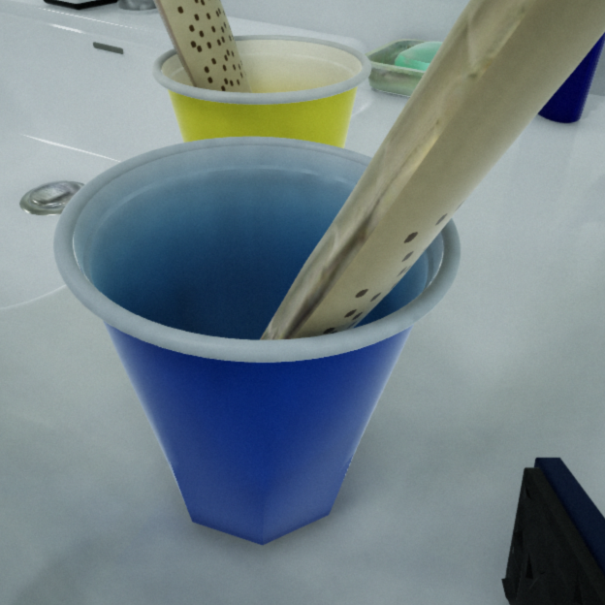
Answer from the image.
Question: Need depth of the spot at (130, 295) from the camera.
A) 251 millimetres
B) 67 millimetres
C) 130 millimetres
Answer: C

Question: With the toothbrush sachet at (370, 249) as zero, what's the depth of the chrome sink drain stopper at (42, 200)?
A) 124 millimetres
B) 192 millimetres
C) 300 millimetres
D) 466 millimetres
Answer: D

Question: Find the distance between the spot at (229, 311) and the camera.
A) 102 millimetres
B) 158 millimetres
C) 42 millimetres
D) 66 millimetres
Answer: B

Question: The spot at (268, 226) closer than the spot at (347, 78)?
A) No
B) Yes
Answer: B

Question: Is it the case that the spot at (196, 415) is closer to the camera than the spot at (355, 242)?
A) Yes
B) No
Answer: B

